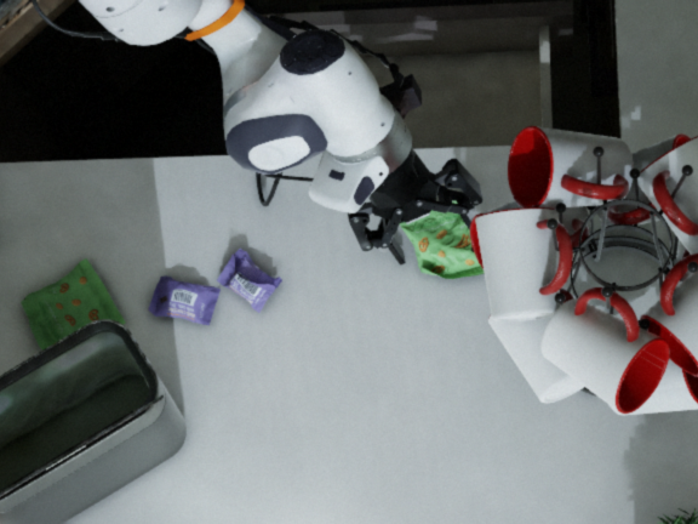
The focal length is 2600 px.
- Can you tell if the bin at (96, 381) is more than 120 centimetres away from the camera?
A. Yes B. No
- A
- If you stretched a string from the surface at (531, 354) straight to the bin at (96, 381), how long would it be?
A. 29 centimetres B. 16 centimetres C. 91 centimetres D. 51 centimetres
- D
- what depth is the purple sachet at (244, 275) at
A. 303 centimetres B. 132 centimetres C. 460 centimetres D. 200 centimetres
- A
